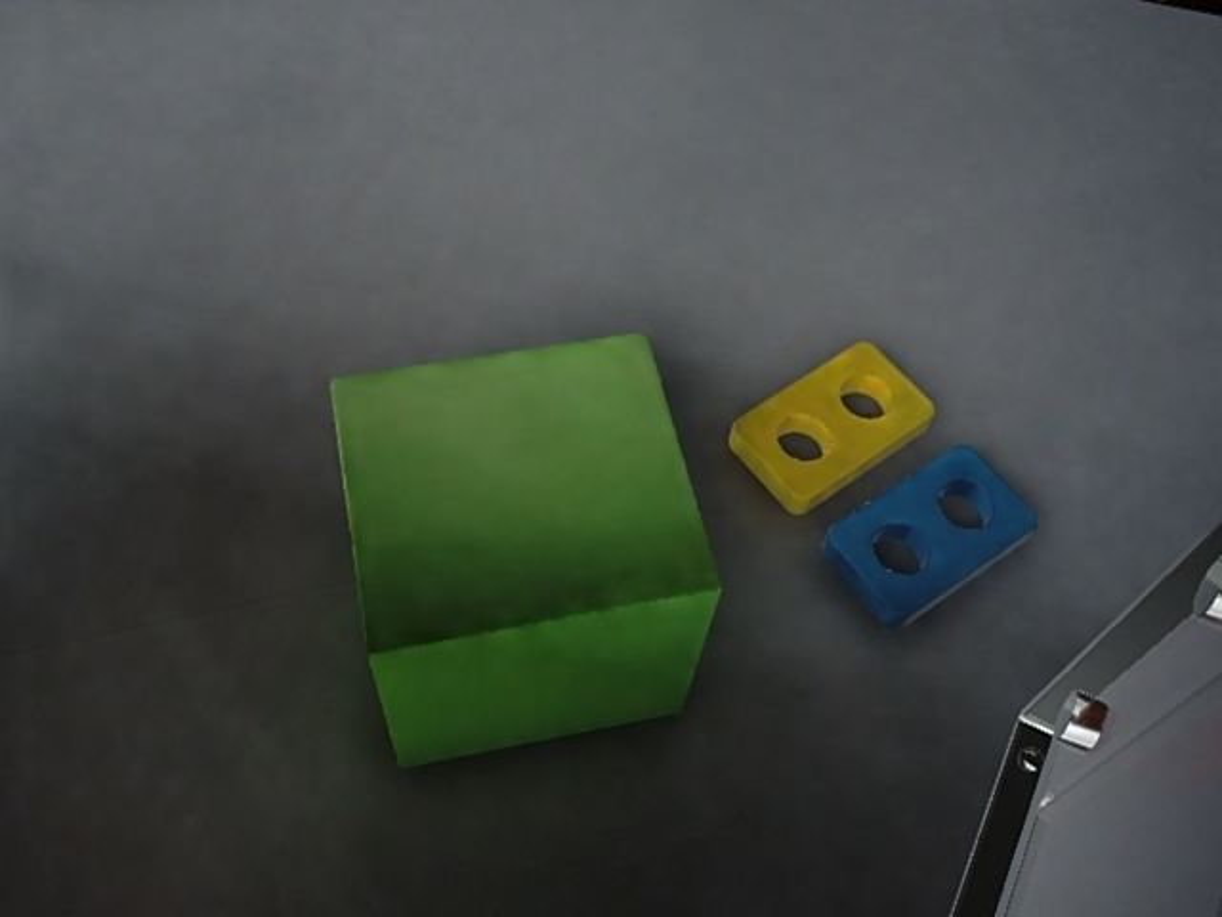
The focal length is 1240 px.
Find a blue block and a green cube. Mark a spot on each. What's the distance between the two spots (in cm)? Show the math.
Blue block: at (898, 593), depth ≈ 26.8 cm
Green cube: at (457, 518), depth ≈ 21.0 cm
Gap across the image ≈ 9.0 cm
Depth gap = 26.8 − 21.0 = 5.8 cm
Straight-line distance = √(gap across the image² + depth gap²) = √(9.0² + 5.8²) = 10.7 cm
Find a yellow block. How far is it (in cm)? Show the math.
Position in the image: (904, 411)
Opposite edges: (800, 379), (864, 473)
Apparent size = √((864 − 800)² + (473 − 379)²) = 114 px
Physical size ≈ 2.7 cm
Distance from the camera = focal length × physical size / apparent size = 1240 × 2.7 / 114 = 29.4 cm
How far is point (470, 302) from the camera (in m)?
0.31
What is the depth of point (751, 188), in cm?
33.7
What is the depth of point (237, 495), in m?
0.28
